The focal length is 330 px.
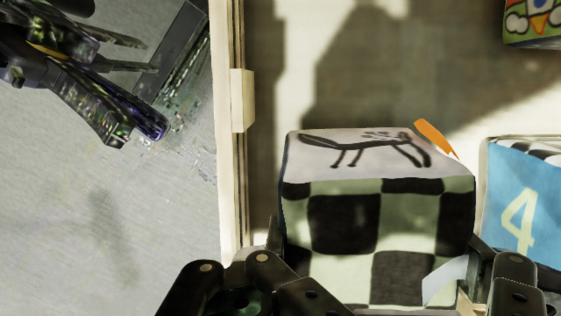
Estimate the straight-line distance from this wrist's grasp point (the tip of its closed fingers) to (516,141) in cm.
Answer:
10.1

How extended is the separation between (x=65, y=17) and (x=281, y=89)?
0.159 m

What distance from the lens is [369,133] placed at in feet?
0.567

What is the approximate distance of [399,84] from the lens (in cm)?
20.1

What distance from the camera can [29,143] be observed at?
1003mm

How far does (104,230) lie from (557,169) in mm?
1165

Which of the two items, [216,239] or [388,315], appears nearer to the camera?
[388,315]

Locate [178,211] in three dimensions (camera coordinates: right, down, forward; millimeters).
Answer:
(-320, 166, 1030)

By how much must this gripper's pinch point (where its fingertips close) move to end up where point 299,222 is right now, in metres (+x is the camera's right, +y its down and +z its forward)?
(-0.031, -0.008, -0.038)

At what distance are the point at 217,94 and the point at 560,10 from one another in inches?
6.17

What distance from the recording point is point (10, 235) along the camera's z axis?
1.079m

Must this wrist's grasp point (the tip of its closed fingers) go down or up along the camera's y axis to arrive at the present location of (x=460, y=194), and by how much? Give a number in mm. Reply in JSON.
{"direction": "up", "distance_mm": 19}

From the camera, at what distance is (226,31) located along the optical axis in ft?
0.496

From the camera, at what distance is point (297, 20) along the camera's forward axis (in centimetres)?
19.5

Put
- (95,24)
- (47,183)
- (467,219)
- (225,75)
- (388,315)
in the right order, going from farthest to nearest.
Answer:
(47,183) → (95,24) → (225,75) → (467,219) → (388,315)

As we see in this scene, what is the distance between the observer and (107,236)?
3.485 feet

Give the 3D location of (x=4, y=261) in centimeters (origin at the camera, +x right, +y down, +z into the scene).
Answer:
(-92.4, 34.5, 110.2)

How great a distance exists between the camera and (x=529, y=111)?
7.92 inches

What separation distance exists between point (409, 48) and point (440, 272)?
131 mm

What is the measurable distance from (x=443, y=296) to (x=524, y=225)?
0.231 feet

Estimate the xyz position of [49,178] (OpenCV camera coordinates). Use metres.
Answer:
(-0.721, 0.064, 1.026)

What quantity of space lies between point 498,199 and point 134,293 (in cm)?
118.8

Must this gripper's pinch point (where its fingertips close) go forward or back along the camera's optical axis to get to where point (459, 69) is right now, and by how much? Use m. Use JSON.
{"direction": "forward", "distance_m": 0.030}

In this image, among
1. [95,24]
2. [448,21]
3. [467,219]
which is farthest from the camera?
[95,24]

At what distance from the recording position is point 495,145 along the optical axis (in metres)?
0.189

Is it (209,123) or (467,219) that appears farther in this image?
(209,123)

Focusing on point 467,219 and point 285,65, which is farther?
point 285,65
